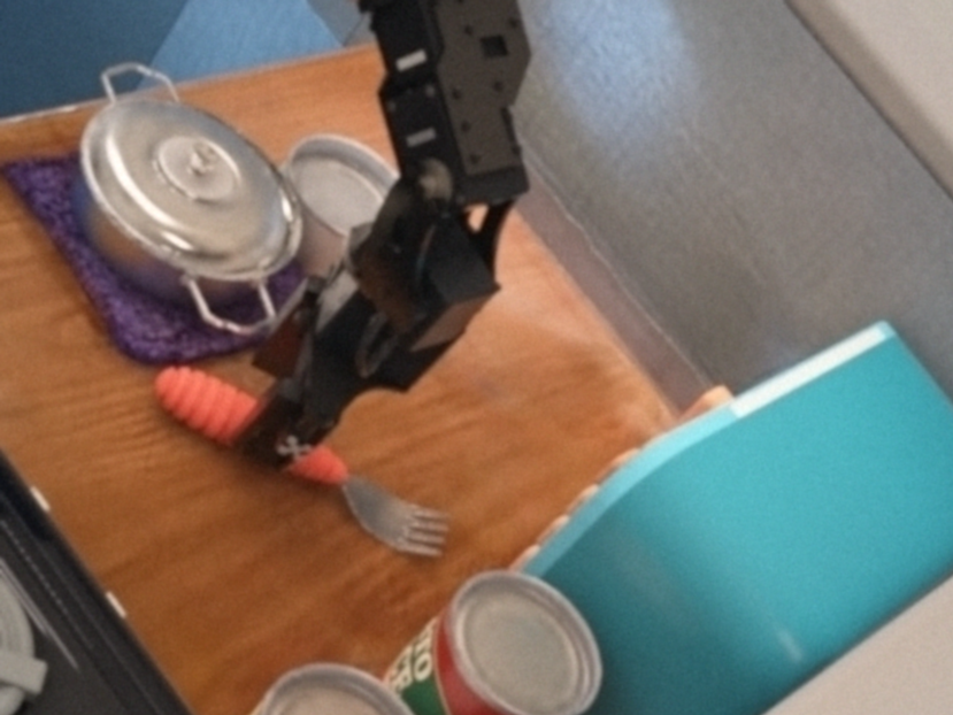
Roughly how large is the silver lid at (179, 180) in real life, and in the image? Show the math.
Physical size ~ 9.5 cm
Edges: (91, 122), (278, 246)
Size in pixels = sqrt((278 - 91)**2 + (246 - 122)**2) = 224 px
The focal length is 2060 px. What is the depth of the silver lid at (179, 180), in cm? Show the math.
Distance from the camera = focal length * physical size / size in pixels = 2060 * 9.5 / 224 = 87.4 cm
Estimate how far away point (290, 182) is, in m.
0.945
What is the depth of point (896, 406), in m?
0.907
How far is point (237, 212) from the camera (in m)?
0.896
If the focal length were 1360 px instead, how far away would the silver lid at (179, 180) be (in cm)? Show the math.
Distance from the camera = focal length * physical size / size in pixels = 1360 * 9.5 / 224 = 57.7 cm
